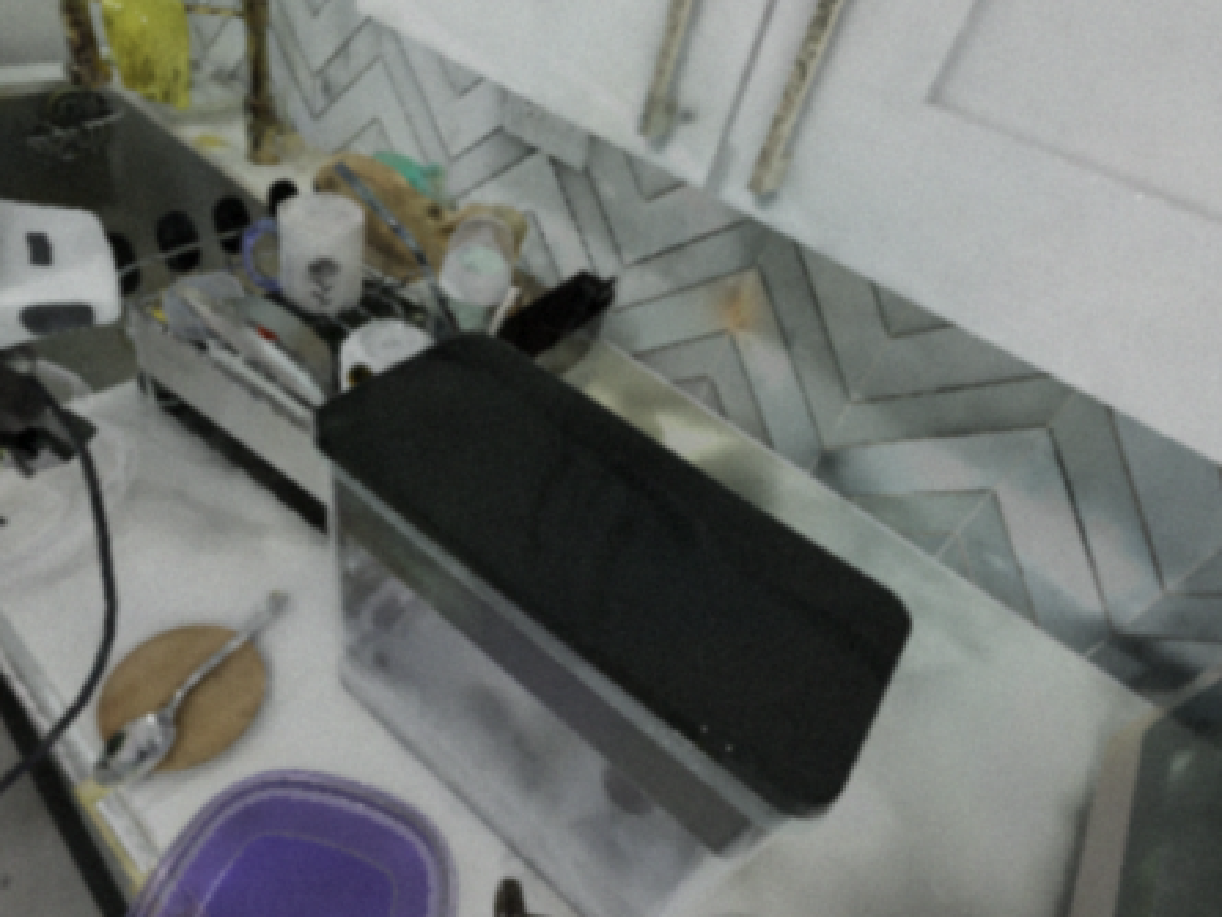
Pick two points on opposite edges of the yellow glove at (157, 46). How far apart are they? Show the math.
True size ≈ 9.6 cm
Edges: (109, 50), (189, 45)
Size in pixels = sqrt((189 - 109)^2 + (50 - 45)^2) = 80 px
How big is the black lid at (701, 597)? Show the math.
True size ≈ 28.7 cm
Edges: (401, 361), (870, 729)
Size in pixels = sqrt((870 - 401)^2 + (729 - 361)^2) = 596 px
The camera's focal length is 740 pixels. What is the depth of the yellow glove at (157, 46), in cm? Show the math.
Depth = focal length * true size / size in pixels = 740 * 9.6 / 80 = 88.8 cm
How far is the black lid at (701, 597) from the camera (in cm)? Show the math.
Depth = focal length * true size / size in pixels = 740 * 28.7 / 596 = 35.6 cm
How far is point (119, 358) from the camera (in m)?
1.057
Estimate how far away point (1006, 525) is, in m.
0.694
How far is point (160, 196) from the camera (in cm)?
123.1
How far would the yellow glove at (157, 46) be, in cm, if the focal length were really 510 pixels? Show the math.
Depth = focal length * true size / size in pixels = 510 * 9.6 / 80 = 61.2 cm
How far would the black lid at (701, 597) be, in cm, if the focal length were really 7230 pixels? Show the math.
Depth = focal length * true size / size in pixels = 7230 * 28.7 / 596 = 348.2 cm
